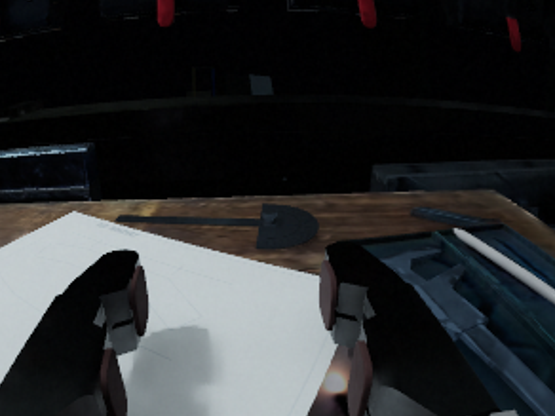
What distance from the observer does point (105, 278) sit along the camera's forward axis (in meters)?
0.15

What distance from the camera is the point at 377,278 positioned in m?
0.16

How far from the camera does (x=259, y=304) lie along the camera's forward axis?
235mm

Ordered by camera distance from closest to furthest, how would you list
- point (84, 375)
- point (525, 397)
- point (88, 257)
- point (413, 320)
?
point (84, 375), point (413, 320), point (525, 397), point (88, 257)

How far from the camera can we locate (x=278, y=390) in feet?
0.56

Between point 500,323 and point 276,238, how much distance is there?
192mm

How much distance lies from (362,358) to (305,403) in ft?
0.24

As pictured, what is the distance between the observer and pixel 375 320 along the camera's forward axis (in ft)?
0.41

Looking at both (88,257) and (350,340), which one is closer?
(350,340)

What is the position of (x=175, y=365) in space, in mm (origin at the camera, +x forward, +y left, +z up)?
(181, 53, -85)

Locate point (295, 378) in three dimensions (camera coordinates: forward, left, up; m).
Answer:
(0.178, -0.011, -0.088)

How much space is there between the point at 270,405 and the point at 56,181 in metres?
0.38

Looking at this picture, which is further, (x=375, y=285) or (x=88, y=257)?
(x=88, y=257)

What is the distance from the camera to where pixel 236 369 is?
18.3 cm

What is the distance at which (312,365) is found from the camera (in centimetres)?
18.7

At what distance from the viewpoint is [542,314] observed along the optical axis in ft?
0.69

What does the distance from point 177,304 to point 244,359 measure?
65 mm
